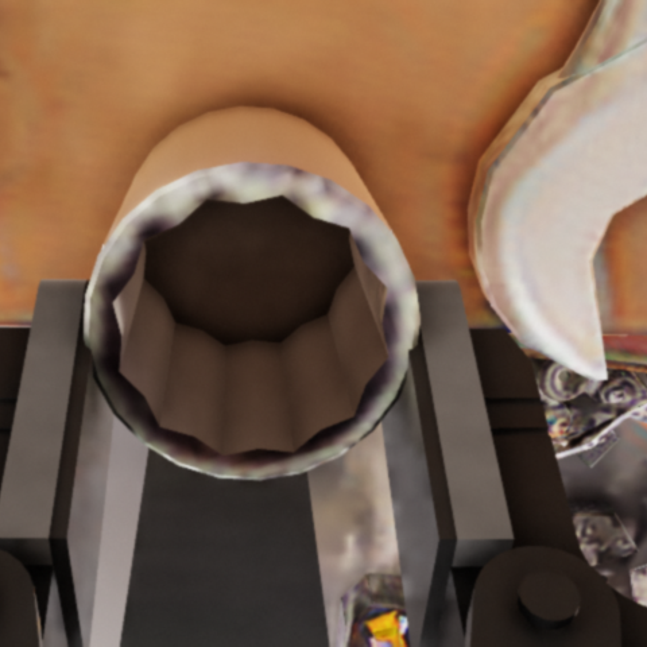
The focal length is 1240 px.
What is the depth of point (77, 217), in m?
0.164
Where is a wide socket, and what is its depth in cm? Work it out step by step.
Position in the image: (299, 289)
Opposite edges: (183, 466), (334, 142)
Span in the image = sqrt((334 - 183)**2 + (466 - 142)**2) = 357 px
Physical span ~ 4.1 cm
Distance from the camera = focal length * physical span / span in the image = 1240 * 4.1 / 357 = 14.2 cm
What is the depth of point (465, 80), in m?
0.158
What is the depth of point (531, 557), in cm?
10.7
